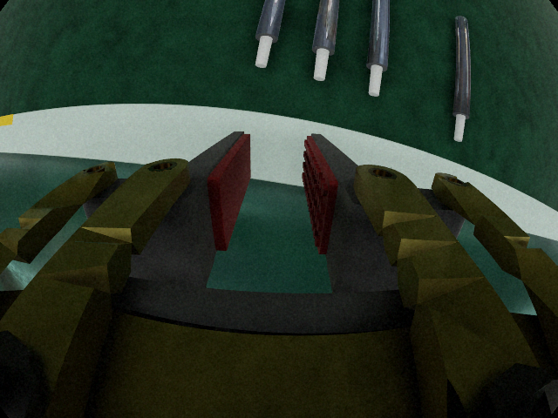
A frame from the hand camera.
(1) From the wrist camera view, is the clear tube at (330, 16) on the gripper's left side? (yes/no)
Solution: no
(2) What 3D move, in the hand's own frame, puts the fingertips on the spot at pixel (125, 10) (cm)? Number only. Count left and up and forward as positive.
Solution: (13.9, 12.8, 9.1)
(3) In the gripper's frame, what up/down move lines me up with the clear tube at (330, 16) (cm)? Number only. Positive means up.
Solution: 9.1
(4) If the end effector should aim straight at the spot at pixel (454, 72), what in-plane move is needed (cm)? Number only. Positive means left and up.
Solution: (-16.1, 6.9)
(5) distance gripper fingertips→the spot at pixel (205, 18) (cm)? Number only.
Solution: 14.1
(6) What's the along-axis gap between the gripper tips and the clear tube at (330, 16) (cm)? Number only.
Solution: 7.6
